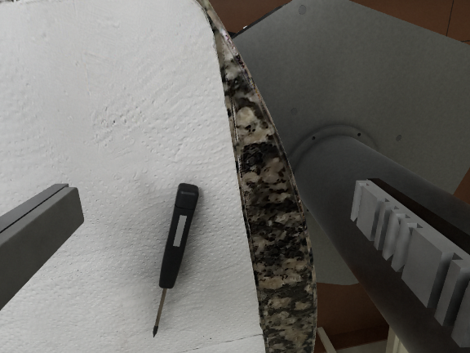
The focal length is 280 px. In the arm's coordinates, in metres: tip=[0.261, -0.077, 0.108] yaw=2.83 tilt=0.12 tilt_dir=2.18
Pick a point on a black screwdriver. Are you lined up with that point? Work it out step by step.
Black screwdriver: at (170, 261)
Where the gripper would land: (211, 146)
Gap right in the image: about -0.022 m
Gap up in the image: about -0.053 m
Image right, in the arm's axes = (cos(yaw), sin(yaw)) = (cos(2.83), sin(2.83)) = (-0.952, 0.307)
Image up, in the arm's axes = (-sin(yaw), cos(yaw)) = (-0.307, -0.952)
Move = gap right * image right + gap up * image up = -0.022 * (-0.952, 0.307) + (-0.053) * (-0.307, -0.952) = (0.037, 0.044) m
Target = tip + move = (0.261, -0.077) + (0.037, 0.044) = (0.298, -0.033) m
Length of the move = sqrt(0.037^2 + 0.044^2) = 0.057 m
Lined up (within 0.02 m)? 0.057 >= 0.02, so no
